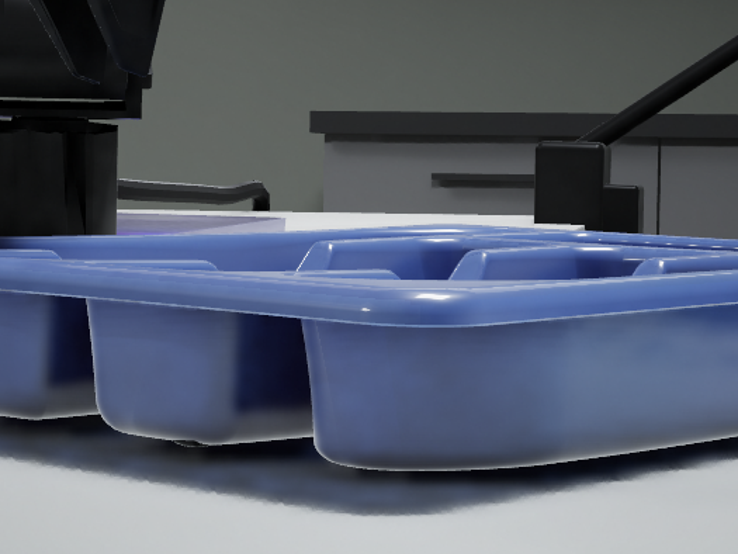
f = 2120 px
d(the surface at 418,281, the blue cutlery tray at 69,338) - 0.128 metres
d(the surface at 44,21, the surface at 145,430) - 0.202 metres
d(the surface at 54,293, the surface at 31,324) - 0.039 metres
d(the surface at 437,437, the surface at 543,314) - 0.043 metres
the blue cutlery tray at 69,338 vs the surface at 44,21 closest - the blue cutlery tray at 69,338
